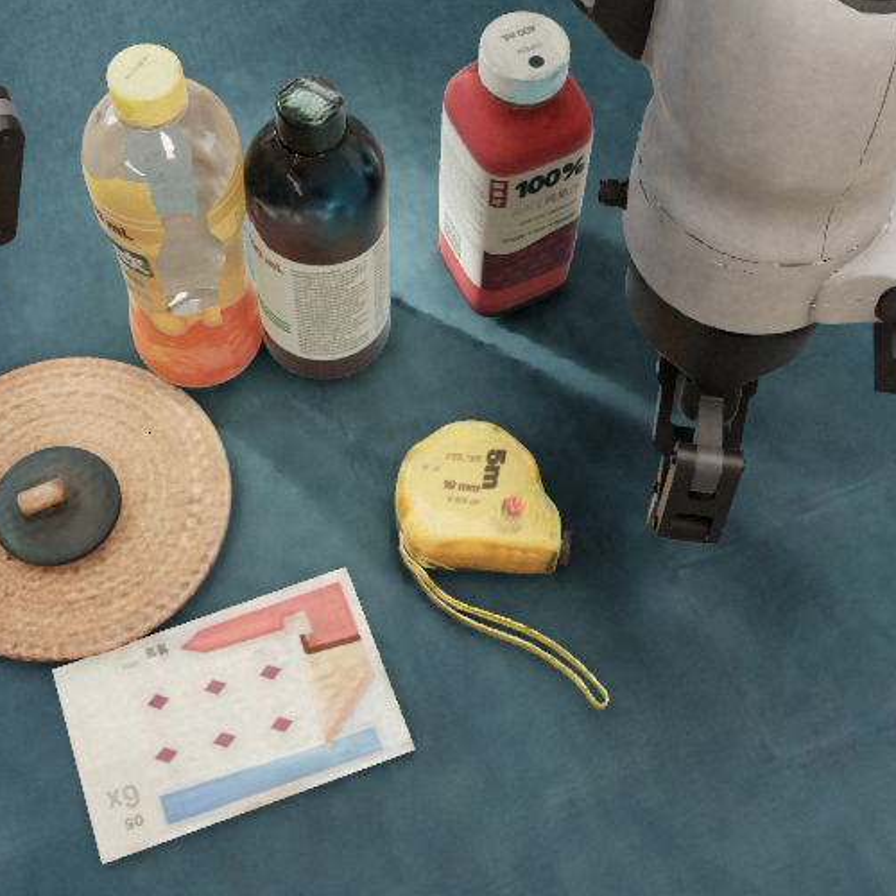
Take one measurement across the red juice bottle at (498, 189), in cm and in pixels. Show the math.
Actual span ≈ 7.4 cm
Edge pixels: (439, 186), (583, 194)
Apparent span = sqrt((583 - 439)^2 + (194 - 186)^2) = 144 px
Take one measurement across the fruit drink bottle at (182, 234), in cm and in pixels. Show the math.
Actual span ≈ 5.8 cm
Edge pixels: (114, 249), (243, 222)
Apparent span = sqrt((243 - 114)^2 + (249 - 222)^2) = 132 px
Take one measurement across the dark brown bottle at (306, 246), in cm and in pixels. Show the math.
Actual span ≈ 6.3 cm
Edge pixels: (251, 249), (388, 243)
Apparent span = sqrt((388 - 251)^2 + (249 - 243)^2) = 137 px
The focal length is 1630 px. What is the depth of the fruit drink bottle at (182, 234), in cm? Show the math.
Distance = focal length * actual span / apparent span = 1630 * 5.8 / 132 = 71.6 cm
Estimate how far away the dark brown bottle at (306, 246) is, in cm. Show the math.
Distance = focal length * actual span / apparent span = 1630 * 6.3 / 137 = 75.0 cm
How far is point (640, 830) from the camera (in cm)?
72.0
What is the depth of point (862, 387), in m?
0.846
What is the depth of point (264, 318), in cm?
80.7
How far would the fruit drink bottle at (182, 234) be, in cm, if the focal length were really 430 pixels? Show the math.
Distance = focal length * actual span / apparent span = 430 * 5.8 / 132 = 18.9 cm
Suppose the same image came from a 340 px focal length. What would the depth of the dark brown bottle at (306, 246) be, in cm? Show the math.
Distance = focal length * actual span / apparent span = 340 * 6.3 / 137 = 15.6 cm
